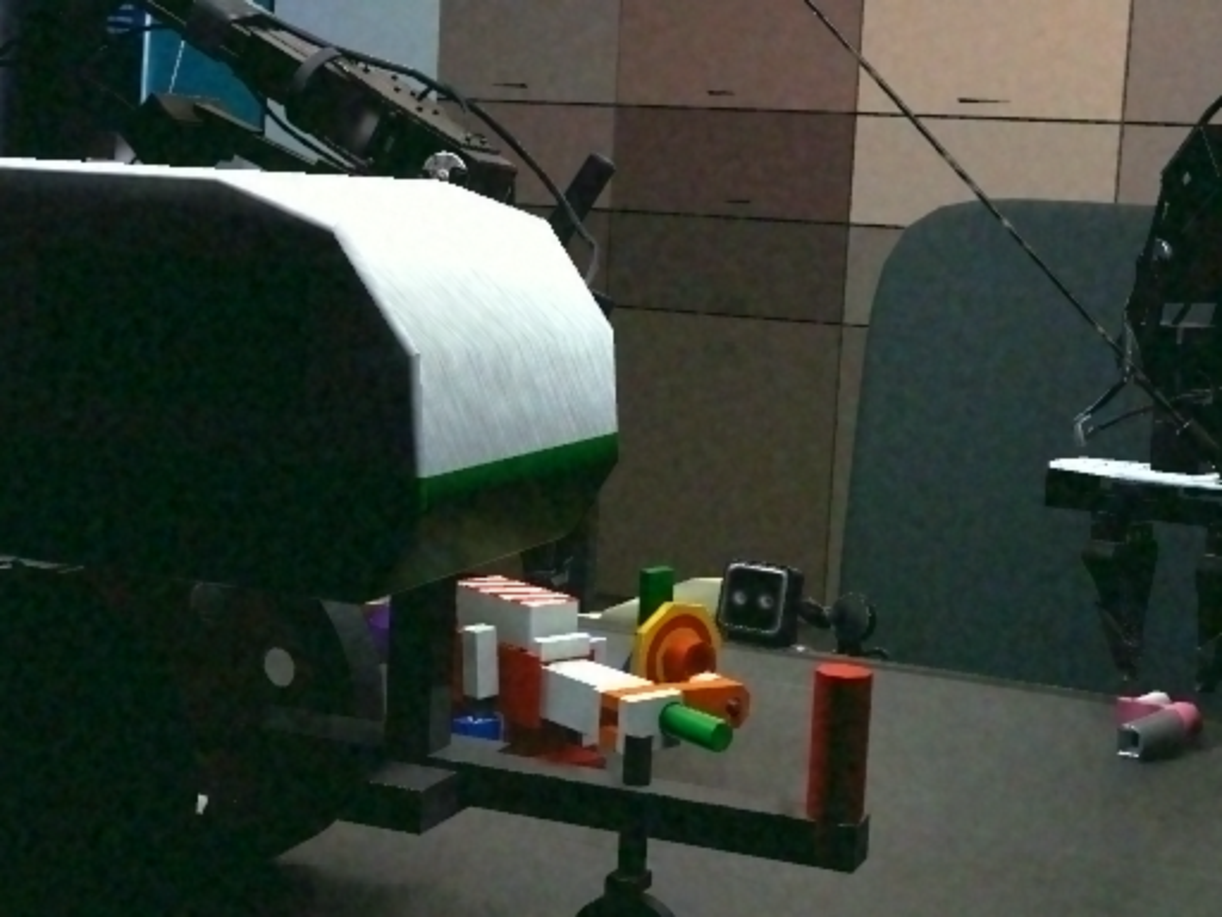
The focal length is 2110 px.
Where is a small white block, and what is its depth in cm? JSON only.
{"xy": [480, 700], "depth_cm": 104.4}
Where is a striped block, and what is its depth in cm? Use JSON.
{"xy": [476, 598], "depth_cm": 106.2}
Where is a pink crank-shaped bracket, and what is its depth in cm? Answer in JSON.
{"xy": [1177, 722], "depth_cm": 114.7}
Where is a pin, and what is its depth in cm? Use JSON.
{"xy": [674, 717], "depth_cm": 97.9}
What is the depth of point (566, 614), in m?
1.045
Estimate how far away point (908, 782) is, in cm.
106.1
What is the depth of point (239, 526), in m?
0.691
